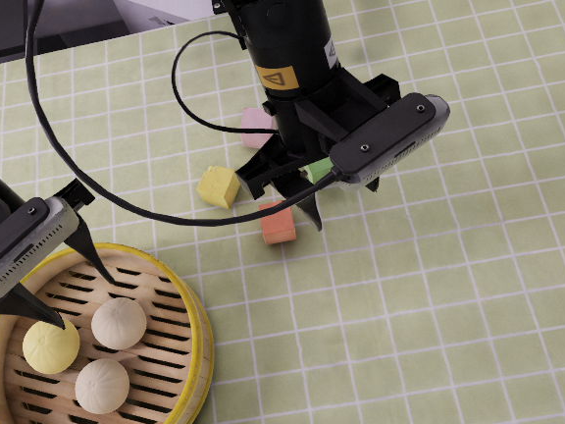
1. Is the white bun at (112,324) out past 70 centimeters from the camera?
no
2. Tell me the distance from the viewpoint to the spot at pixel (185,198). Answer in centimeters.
I'd estimate 65 centimeters.
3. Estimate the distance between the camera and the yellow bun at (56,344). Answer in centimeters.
Approximately 54 centimeters.
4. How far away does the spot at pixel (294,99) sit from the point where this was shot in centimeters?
Depth: 37 centimeters.
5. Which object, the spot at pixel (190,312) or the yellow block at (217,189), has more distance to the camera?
The yellow block at (217,189) is the more distant one.
